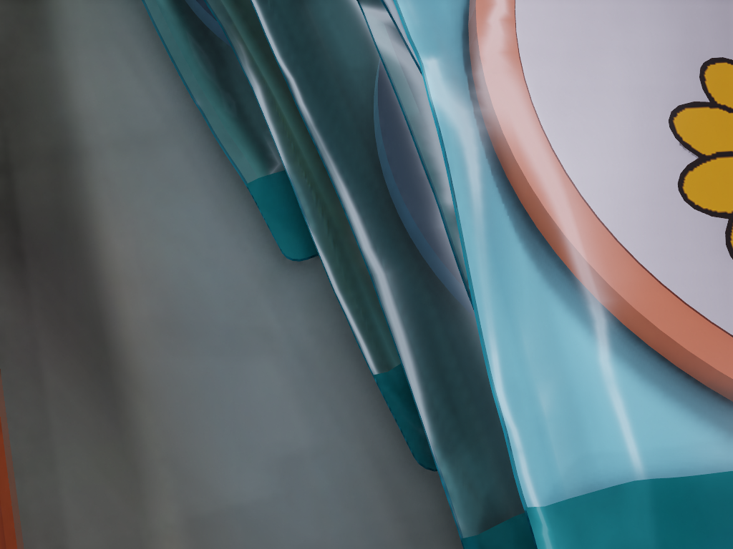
(1) Is the spot at pixel (281, 194) farther from the camera than the spot at pixel (431, 468)? Return JSON.
Solution: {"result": true}
(2) Estimate the camera's range to the spot at pixel (207, 228). (Unit: centimetres) Round it. Return JSON.
Solution: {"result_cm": 38}
(3) What's the z-distance of the spot at pixel (655, 546) from the camera? (Unit: centimetres) Round it. Return JSON.
Solution: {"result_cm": 22}
(4) The spot at pixel (118, 33) and the spot at pixel (374, 385): distance? (Unit: centimetres) Round it. Return JSON.
Solution: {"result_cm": 12}
(5) Let me know whether the spot at pixel (16, 131) is farther from the camera than 50cm. Return JSON.
Solution: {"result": false}
(6) Please tell me whether the spot at pixel (118, 33) or the spot at pixel (374, 385) is farther from the camera. Return JSON.
Solution: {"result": "spot at pixel (118, 33)"}
